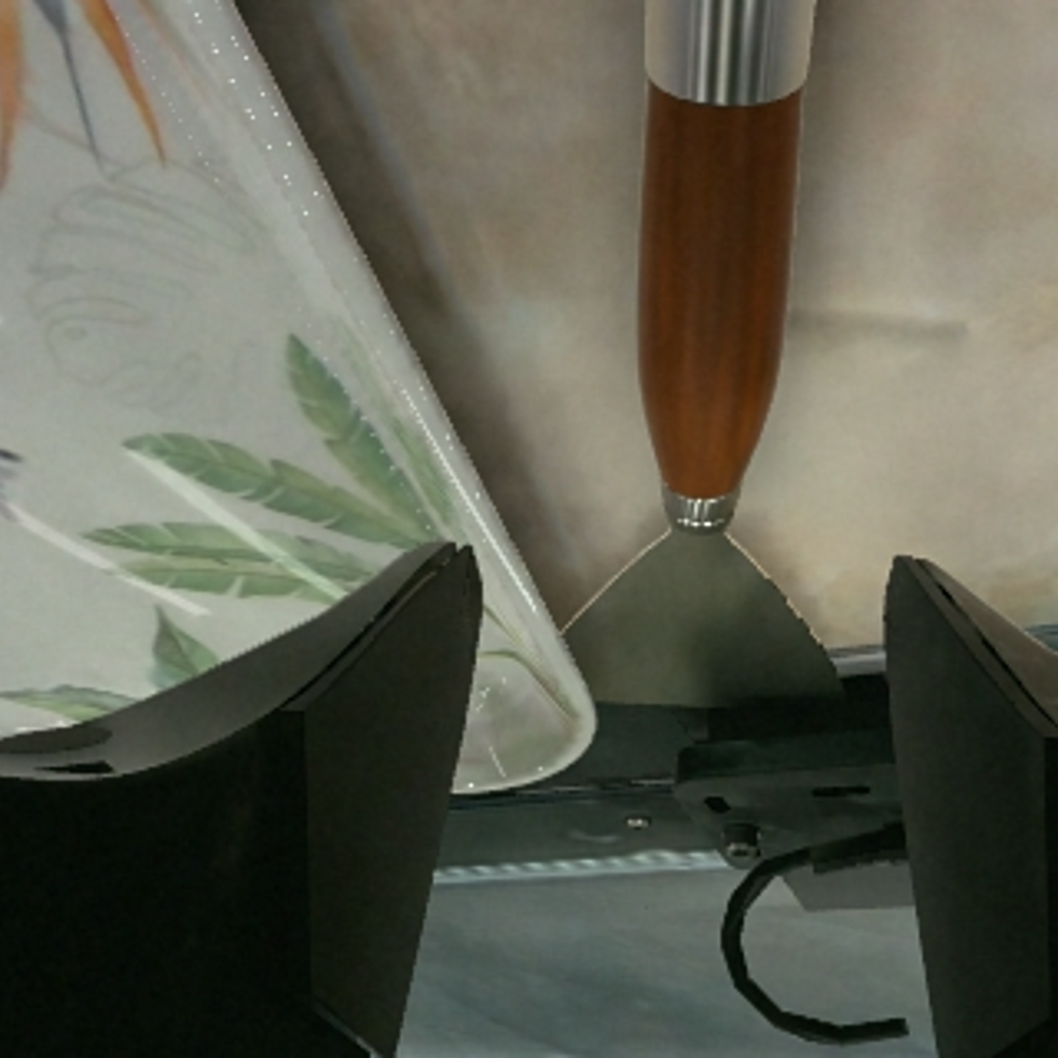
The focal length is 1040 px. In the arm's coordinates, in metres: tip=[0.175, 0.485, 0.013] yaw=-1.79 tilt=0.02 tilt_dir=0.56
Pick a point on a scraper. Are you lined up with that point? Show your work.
Scraper: at (752, 114)
Spot straight below the gripper: (696, 385)
Error right in the image ≈ 0.006 m
Error up in the image ≈ 0.045 m
Image right, in the arm's axes = (cos(yaw), sin(yaw)) = (cos(-1.79), sin(-1.79)) = (-0.217, -0.976)
Image up, in the arm's axes = (-sin(yaw), cos(yaw)) = (0.976, -0.217)
Move = error right * image right + error up * image up = 0.006 * (-0.217, -0.976) + 0.045 * (0.976, -0.217) = (0.043, -0.016) m
Goal = tip + move = (0.175, 0.485) + (0.043, -0.016) = (0.218, 0.469) m
Distance to move = sqrt(0.043^2 + (-0.016)^2) = 0.046 m
Lined up (within 0.02 m)? 0.046 >= 0.02, so no
